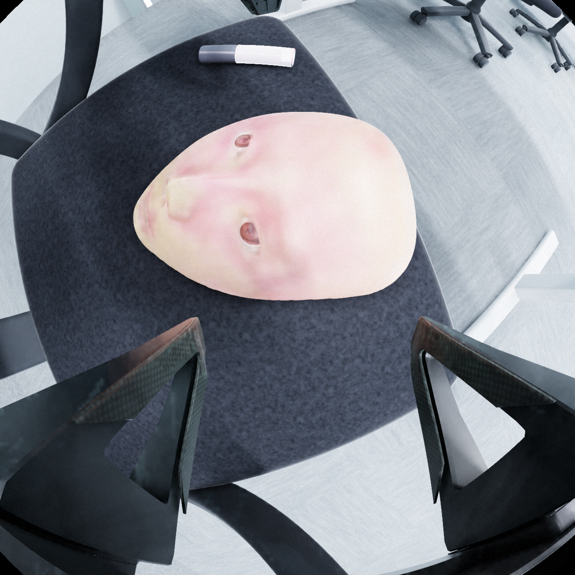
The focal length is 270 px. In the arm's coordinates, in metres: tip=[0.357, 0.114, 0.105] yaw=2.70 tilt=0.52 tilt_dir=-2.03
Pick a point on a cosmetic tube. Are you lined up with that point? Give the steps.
Cosmetic tube: at (265, 56)
Going straight down, the gripper lands at: (296, 306)
Gap right in the picture ≈ -0.025 m
Gap up in the picture ≈ 0.217 m
Picture right, in the arm's axes = (cos(yaw), sin(yaw)) = (cos(2.70), sin(2.70)) = (-0.904, 0.427)
Picture up, in the arm's axes = (-sin(yaw), cos(yaw)) = (-0.427, -0.904)
Move = gap right * picture right + gap up * picture up = -0.025 * (-0.904, 0.427) + 0.217 * (-0.427, -0.904) = (-0.070, -0.207) m
Goal = tip + move = (0.357, 0.114) + (-0.070, -0.207) = (0.287, -0.093) m
Distance to move = sqrt((-0.070)^2 + (-0.207)^2) = 0.219 m
Lined up (within 0.02 m)? 0.219 >= 0.02, so no
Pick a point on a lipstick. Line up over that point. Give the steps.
Lipstick: at (211, 53)
Going straight down, the gripper lands at: (296, 306)
Gap right in the picture ≈ -0.075 m
Gap up in the picture ≈ 0.228 m
Picture right, in the arm's axes = (cos(yaw), sin(yaw)) = (cos(2.70), sin(2.70)) = (-0.904, 0.427)
Picture up, in the arm's axes = (-sin(yaw), cos(yaw)) = (-0.427, -0.904)
Move = gap right * picture right + gap up * picture up = -0.075 * (-0.904, 0.427) + 0.228 * (-0.427, -0.904) = (-0.030, -0.238) m
Goal = tip + move = (0.357, 0.114) + (-0.030, -0.238) = (0.327, -0.124) m
Distance to move = sqrt((-0.030)^2 + (-0.238)^2) = 0.240 m
Lined up already (within 0.02 m)? 0.240 >= 0.02, so no
